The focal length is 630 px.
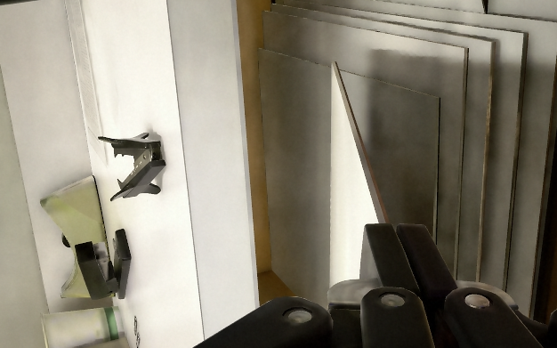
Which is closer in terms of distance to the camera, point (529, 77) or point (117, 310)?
point (529, 77)

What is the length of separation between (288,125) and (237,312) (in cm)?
19.4

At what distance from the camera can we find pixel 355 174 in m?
0.252

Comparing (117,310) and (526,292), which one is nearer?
(526,292)

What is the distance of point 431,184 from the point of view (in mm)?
374

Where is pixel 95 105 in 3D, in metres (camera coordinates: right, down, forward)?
(-0.213, -0.080, 0.739)

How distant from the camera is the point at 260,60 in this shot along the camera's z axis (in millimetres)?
595

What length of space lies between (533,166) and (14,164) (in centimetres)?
81.5

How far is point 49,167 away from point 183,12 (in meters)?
0.652

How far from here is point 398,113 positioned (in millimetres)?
395

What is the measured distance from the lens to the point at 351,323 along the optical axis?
4.88 inches

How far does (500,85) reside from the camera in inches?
12.71

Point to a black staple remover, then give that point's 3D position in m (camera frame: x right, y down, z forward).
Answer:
[153, 157], at (-0.085, -0.012, 0.432)

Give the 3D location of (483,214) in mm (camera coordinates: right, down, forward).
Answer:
(112, 22, 347)

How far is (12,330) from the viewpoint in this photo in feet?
3.321

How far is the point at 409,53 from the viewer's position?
0.377 m

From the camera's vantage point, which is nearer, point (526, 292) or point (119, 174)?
point (526, 292)

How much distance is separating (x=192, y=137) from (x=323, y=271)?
0.218m
